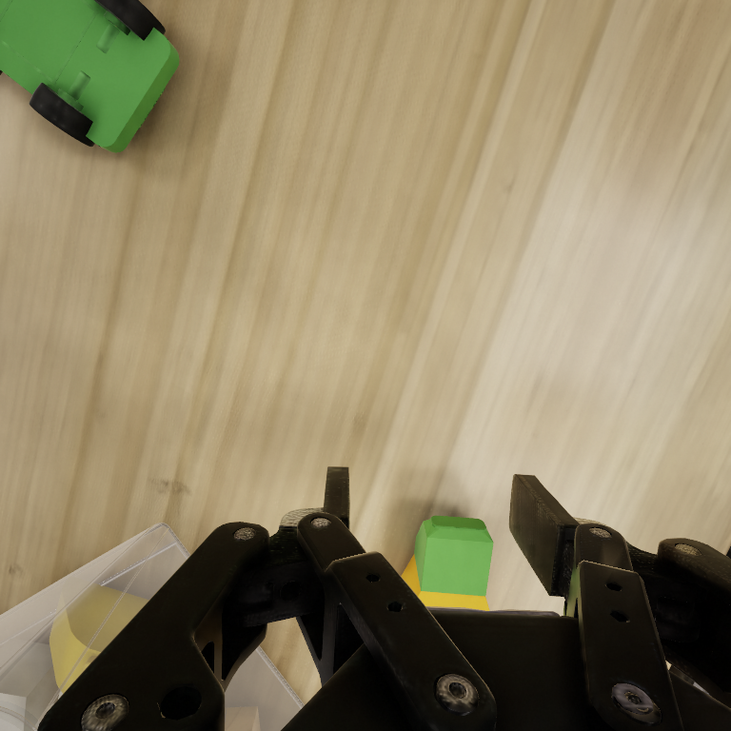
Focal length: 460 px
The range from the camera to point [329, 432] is 9.5 inches.
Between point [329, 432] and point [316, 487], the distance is 1.3 inches.
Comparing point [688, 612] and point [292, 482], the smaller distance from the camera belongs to point [688, 612].
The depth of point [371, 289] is 9.0 inches.
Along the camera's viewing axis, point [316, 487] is 9.8 inches out.
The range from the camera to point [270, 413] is 9.5 inches.
